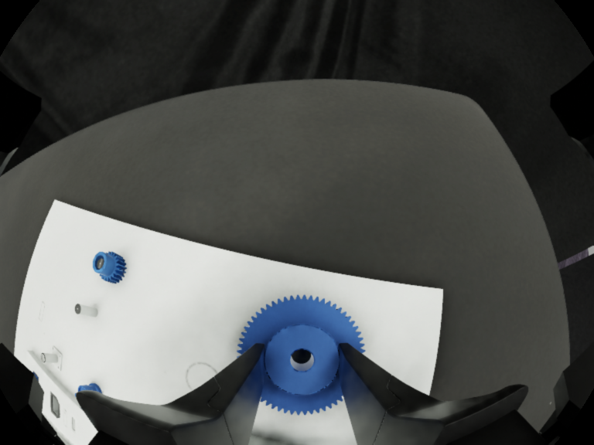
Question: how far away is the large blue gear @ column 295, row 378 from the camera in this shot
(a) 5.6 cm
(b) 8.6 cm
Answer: (b) 8.6 cm

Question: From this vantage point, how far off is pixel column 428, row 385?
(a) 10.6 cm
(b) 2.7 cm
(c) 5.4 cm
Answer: (a) 10.6 cm

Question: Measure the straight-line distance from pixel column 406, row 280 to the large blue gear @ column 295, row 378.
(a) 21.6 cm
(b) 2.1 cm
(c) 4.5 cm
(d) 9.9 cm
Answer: (d) 9.9 cm

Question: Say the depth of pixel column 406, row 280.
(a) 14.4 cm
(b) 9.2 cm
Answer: (a) 14.4 cm

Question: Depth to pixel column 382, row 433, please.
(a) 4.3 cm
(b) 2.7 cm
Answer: (a) 4.3 cm

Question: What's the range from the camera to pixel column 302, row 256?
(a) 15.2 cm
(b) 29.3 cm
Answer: (a) 15.2 cm

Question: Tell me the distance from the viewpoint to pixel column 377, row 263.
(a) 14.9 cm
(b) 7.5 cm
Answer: (a) 14.9 cm

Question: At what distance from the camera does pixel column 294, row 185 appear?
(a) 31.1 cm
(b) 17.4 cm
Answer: (b) 17.4 cm

